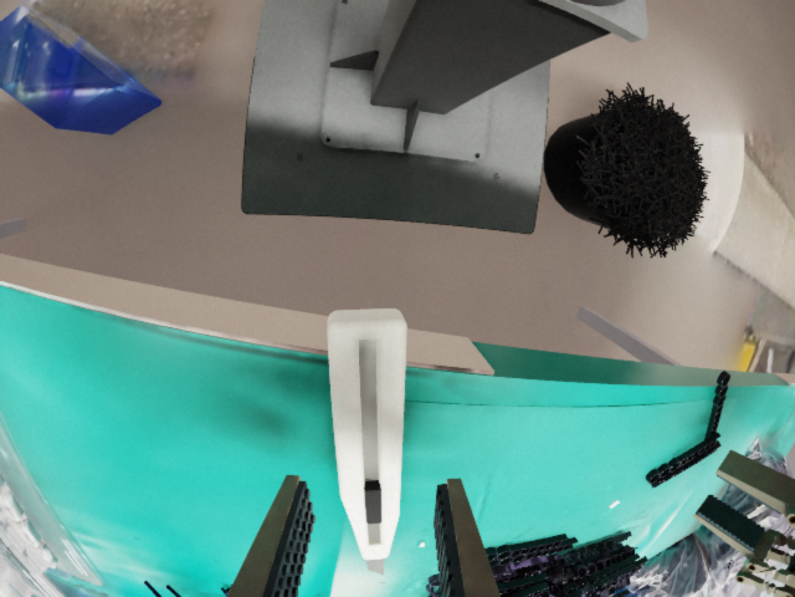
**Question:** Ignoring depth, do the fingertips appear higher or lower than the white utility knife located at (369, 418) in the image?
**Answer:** lower

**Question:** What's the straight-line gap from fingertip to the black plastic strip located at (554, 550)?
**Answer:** 16.1 centimeters

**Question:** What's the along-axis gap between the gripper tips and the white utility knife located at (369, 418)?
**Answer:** 1.8 centimeters

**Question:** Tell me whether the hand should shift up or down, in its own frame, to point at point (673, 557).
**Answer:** down

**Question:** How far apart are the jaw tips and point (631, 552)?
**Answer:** 24.1 centimeters

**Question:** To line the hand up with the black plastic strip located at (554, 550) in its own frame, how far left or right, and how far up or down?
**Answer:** right 10.7 centimeters and down 11.2 centimeters

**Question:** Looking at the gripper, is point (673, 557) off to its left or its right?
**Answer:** right

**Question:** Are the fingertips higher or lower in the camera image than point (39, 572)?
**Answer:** higher

